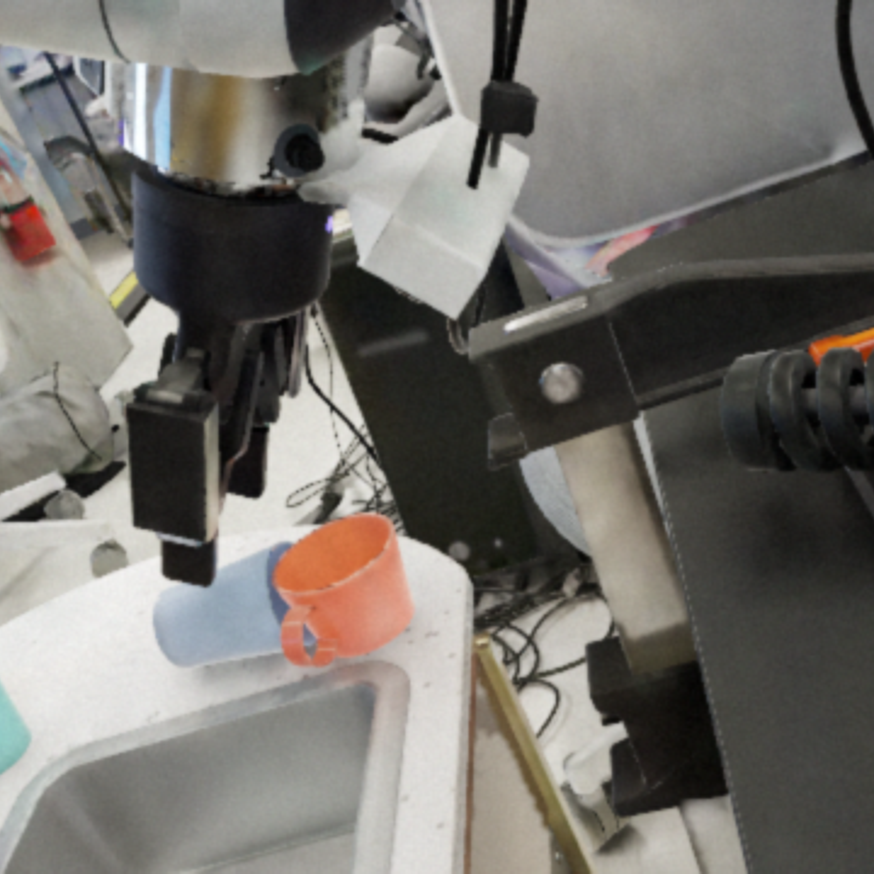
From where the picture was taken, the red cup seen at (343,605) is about 49.0cm away.
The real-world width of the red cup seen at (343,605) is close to 5.2cm.
